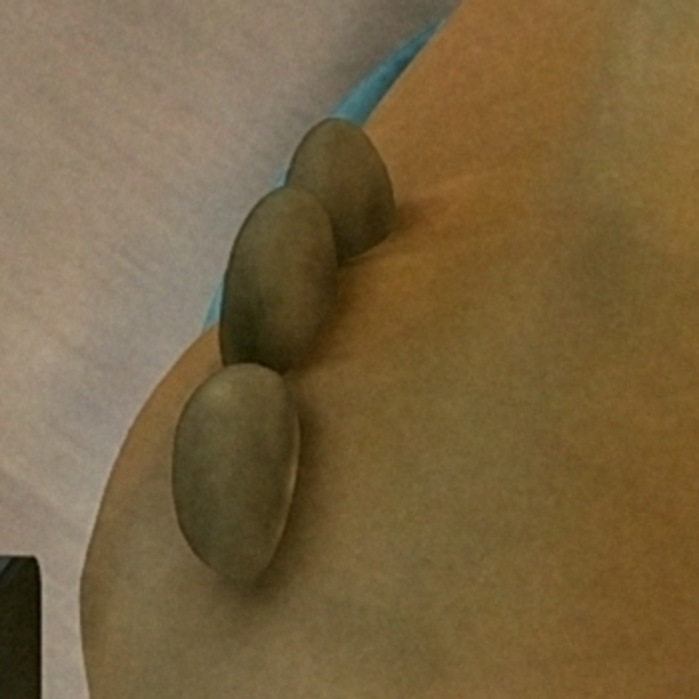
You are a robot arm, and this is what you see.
Q: Does the gap between the lens and the yellow animal toy at (578, 596) exceed 20 cm? Yes or no?
A: no
Q: Can you tell how far pixel (234, 550) is from the camera?
A: 12.6 cm
Q: Quick one: depth of pixel (534, 334)?
A: 13.3 cm
Q: Does the camera see pixel (82, 14) from a shorter distance than pixel (308, 658)? Yes or no?
A: no
Q: Find the distance between the yellow animal toy at (578, 596) and pixel (552, 490).
A: 1.0 cm
